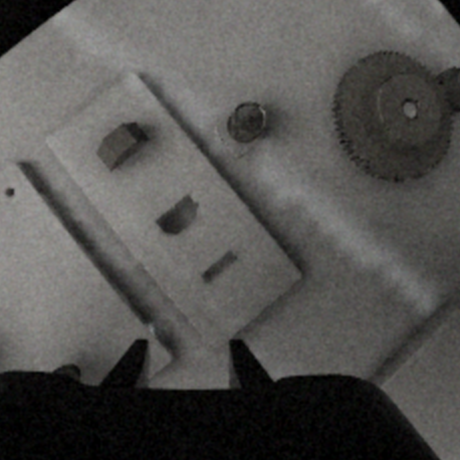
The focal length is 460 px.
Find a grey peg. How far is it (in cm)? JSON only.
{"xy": [123, 135], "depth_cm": 17.7}
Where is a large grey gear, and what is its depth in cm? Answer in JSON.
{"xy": [360, 105], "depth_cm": 19.9}
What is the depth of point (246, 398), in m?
0.036
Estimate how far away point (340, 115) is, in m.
0.202
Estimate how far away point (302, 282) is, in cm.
19.9
